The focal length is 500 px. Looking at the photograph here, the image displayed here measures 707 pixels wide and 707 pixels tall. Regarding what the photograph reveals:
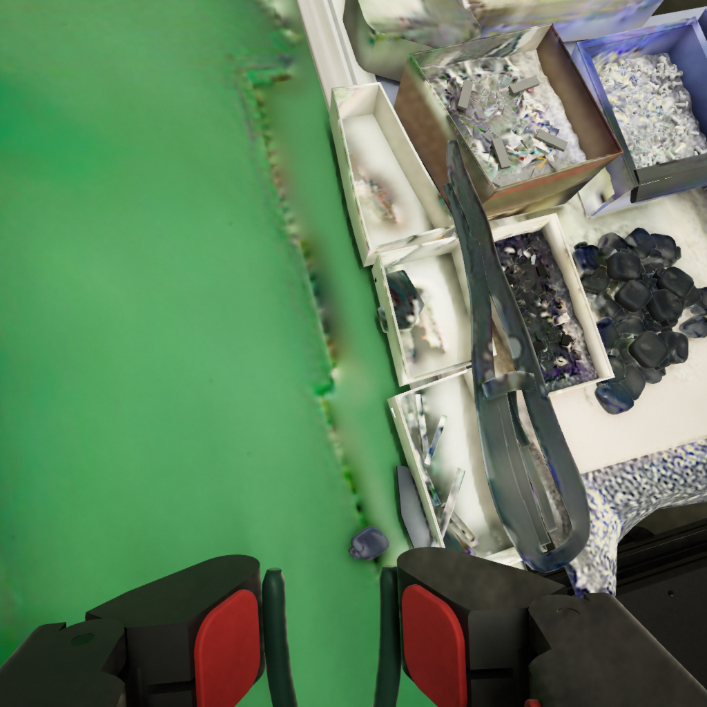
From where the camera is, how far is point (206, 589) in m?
0.168

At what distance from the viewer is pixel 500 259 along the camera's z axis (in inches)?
17.86

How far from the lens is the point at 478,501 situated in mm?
422

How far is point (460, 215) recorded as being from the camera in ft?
1.275

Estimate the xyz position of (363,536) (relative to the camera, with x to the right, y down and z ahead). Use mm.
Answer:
(8, 150, 411)

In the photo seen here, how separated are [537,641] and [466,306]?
0.341 metres

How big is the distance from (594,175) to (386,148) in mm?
184

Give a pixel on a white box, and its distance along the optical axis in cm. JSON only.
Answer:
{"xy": [403, 215], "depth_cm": 46.1}

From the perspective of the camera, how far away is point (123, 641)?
0.141m

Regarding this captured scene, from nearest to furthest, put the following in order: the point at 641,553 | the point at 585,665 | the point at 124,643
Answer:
the point at 585,665, the point at 124,643, the point at 641,553

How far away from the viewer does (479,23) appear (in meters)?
0.470

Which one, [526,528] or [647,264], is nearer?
[526,528]

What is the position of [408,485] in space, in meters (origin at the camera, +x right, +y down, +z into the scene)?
(0.045, 0.109, 0.413)

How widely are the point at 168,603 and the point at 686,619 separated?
2.855 feet

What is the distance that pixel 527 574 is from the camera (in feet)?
0.550

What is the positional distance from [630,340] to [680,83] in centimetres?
23.8

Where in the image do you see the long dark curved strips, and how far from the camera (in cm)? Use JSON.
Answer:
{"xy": [517, 523], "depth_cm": 38.4}

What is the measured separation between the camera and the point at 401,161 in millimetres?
461

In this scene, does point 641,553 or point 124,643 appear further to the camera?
point 641,553
